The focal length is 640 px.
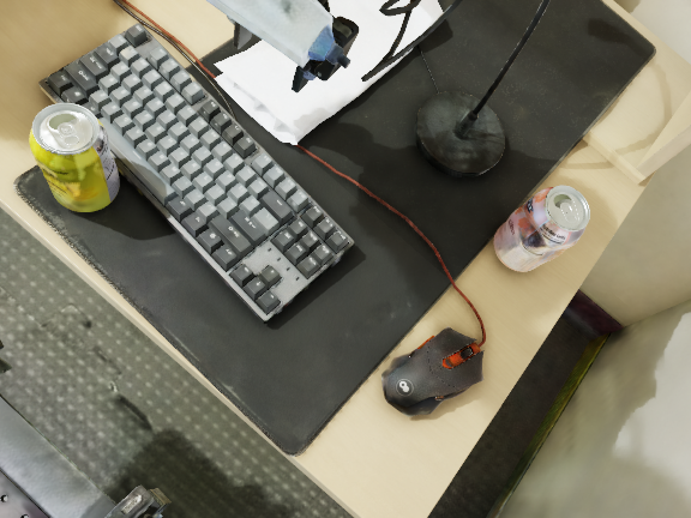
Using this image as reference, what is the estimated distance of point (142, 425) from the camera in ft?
4.42

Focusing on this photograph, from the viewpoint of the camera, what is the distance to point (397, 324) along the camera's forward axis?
709mm

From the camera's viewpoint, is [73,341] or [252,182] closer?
[252,182]

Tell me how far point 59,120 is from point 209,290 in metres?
0.22

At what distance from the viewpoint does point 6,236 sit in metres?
1.43

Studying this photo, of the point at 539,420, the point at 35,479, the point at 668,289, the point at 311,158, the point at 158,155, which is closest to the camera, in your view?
the point at 35,479

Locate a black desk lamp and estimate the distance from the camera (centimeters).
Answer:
(475, 138), 80.2 centimeters

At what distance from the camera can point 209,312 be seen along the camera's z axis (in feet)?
2.20

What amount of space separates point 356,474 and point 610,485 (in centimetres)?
65.7

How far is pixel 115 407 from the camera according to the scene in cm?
134.9

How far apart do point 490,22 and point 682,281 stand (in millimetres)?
771

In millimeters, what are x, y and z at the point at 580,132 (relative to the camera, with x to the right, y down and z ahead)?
(318, -171, 852)

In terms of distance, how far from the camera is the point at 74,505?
60.5cm

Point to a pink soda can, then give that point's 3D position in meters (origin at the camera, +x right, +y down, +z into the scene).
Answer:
[534, 244], at (0.210, -0.017, 0.701)

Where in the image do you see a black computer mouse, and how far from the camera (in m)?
(440, 380), 0.659 m

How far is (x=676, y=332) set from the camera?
1.28 meters

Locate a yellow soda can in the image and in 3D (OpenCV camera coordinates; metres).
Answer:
(74,136), at (-0.239, -0.109, 0.581)

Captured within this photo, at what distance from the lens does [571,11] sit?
3.056ft

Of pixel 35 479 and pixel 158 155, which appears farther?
pixel 158 155

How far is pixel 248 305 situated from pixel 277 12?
0.31 metres

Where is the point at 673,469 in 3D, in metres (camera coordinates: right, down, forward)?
(0.508, 0.326, 0.966)
